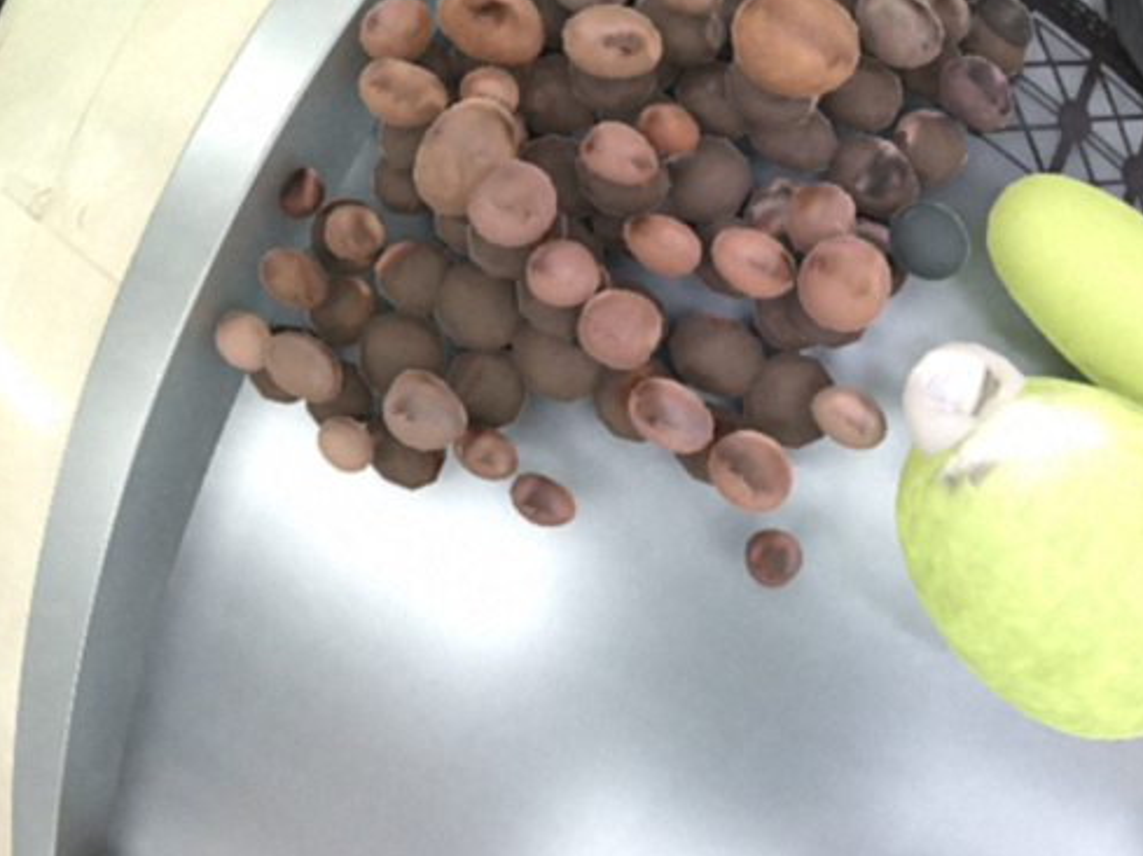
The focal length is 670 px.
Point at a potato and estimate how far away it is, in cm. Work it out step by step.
Location: (407, 410)
Opposite edges: (392, 382), (451, 441)
Size in the image = √((451 - 392)² + (441 - 382)²) = 83 px
Physical size ≈ 3.0 cm
Distance = focal length × physical size / size in the image = 670 × 3.0 / 83 = 24.2 cm
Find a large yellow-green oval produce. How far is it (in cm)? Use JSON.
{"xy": [1008, 553], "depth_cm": 16.5}
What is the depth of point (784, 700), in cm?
27.2
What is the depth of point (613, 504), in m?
0.274
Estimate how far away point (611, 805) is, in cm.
28.3
